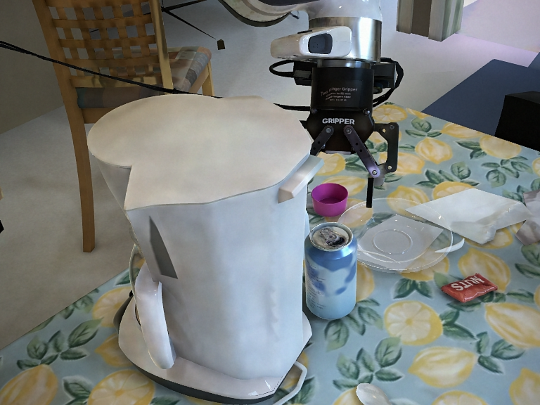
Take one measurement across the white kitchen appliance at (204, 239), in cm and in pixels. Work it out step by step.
Physical size ~ 34.5 cm
Opposite edges: (203, 399), (206, 95)
Size in pixels = sqrt((206 - 203)**2 + (399 - 95)**2) = 304 px
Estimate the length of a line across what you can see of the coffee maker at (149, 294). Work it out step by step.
Physical size ~ 2.9 cm
Opposite edges: (134, 299), (161, 292)
Size in pixels = sqrt((161 - 134)**2 + (299 - 292)**2) = 28 px
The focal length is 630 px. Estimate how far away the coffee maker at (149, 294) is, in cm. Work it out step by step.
Distance = focal length * physical size / size in pixels = 630 * 2.9 / 28 = 65.2 cm
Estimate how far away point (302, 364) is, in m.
0.775
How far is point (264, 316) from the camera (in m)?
0.672
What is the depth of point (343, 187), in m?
1.021
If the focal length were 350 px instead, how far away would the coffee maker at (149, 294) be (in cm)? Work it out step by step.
Distance = focal length * physical size / size in pixels = 350 * 2.9 / 28 = 36.2 cm
